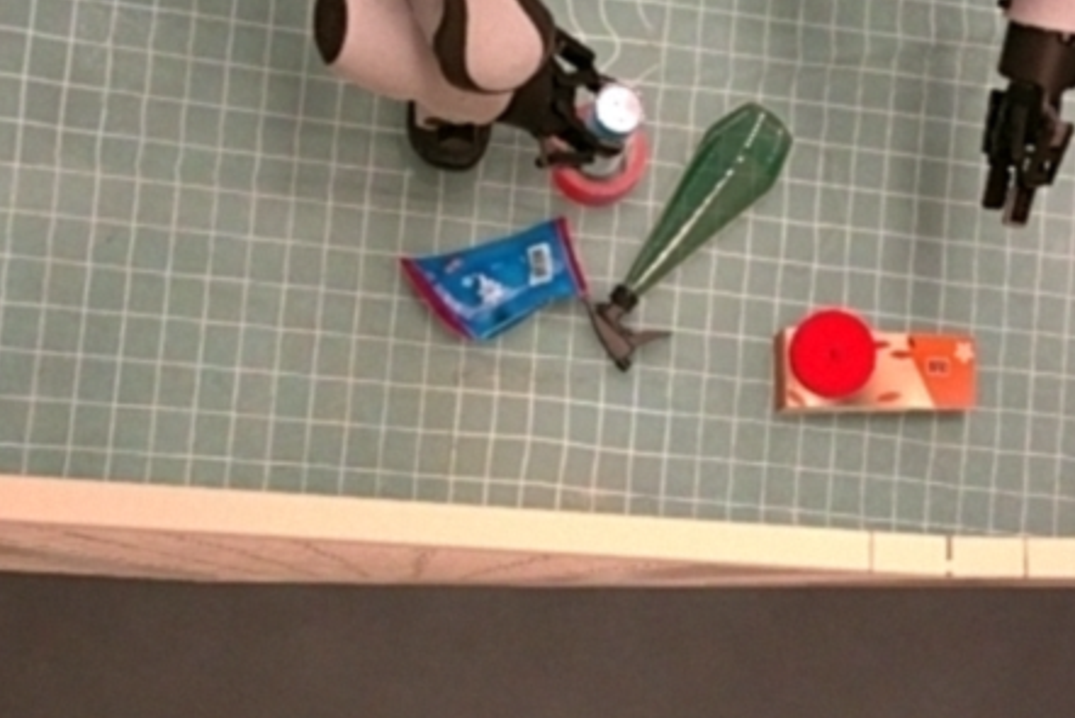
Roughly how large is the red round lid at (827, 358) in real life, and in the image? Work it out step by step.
True size: about 9.7 cm
Edge pixels: (802, 384), (863, 323)
Size in pixels = sqrt((863 - 802)^2 + (384 - 323)^2) = 86 px
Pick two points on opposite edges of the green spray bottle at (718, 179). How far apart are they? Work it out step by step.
True size: about 23.3 cm
Edge pixels: (625, 273), (780, 118)
Size in pixels = sqrt((780 - 625)^2 + (273 - 118)^2) = 219 px
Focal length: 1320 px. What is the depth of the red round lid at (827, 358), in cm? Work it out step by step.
Distance from the camera = focal length * true size / size in pixels = 1320 * 9.7 / 86 = 148.9 cm
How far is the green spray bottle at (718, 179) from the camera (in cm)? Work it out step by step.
Distance from the camera = focal length * true size / size in pixels = 1320 * 23.3 / 219 = 140.4 cm
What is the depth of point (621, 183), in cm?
142.7
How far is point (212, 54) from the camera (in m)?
1.403
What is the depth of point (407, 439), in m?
1.416
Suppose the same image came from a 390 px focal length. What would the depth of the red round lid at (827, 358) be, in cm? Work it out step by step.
Distance from the camera = focal length * true size / size in pixels = 390 * 9.7 / 86 = 44.0 cm
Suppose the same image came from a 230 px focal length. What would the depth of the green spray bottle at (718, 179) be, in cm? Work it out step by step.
Distance from the camera = focal length * true size / size in pixels = 230 * 23.3 / 219 = 24.5 cm
